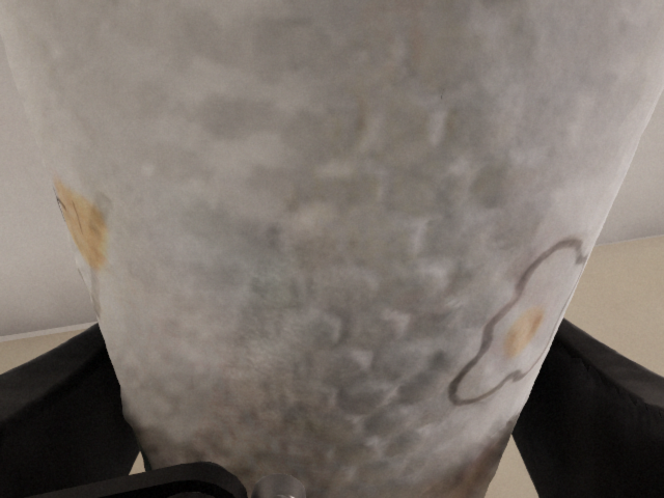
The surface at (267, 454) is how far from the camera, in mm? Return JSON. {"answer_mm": 67}
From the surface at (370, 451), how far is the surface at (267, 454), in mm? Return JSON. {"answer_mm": 13}
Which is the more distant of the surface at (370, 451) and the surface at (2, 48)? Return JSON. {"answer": "surface at (2, 48)"}
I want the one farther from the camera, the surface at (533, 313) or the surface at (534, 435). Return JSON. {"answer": "surface at (534, 435)"}
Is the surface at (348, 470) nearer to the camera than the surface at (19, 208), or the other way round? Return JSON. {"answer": "surface at (348, 470)"}
